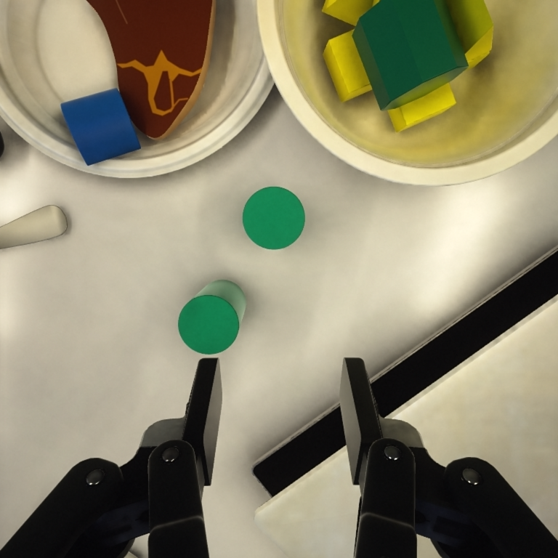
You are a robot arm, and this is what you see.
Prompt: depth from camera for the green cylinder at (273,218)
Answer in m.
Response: 0.186

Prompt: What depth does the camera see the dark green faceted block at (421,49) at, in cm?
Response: 17.6

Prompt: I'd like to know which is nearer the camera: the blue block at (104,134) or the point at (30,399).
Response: blue block at (104,134)

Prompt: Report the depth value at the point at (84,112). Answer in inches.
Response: 8.1

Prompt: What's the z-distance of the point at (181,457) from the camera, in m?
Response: 0.108

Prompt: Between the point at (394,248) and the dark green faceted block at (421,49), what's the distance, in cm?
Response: 10.8

